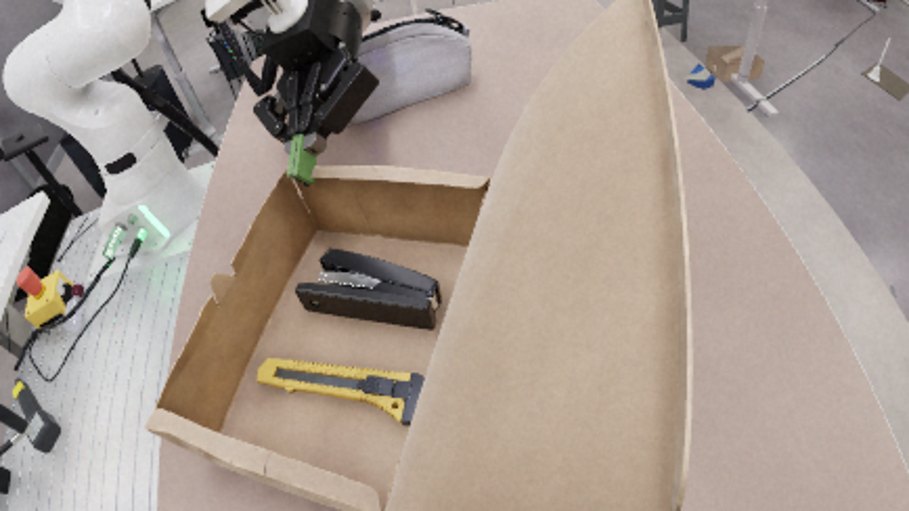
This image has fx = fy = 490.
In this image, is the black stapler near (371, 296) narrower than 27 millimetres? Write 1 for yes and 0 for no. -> 0
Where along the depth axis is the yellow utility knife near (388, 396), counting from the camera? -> about 338 millimetres
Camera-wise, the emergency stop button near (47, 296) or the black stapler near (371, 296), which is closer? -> the black stapler
